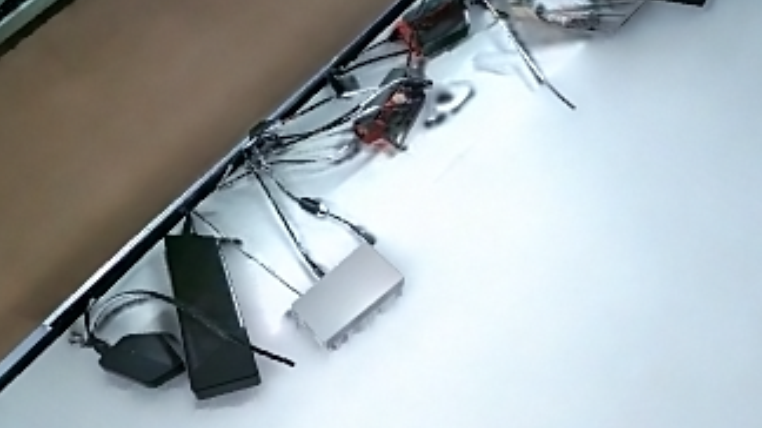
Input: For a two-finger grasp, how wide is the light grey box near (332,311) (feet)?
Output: 0.2 feet
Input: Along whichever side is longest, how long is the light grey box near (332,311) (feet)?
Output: 0.4 feet
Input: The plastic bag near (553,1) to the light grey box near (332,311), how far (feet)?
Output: 1.7 feet
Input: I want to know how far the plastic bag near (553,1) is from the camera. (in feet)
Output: 4.8 feet
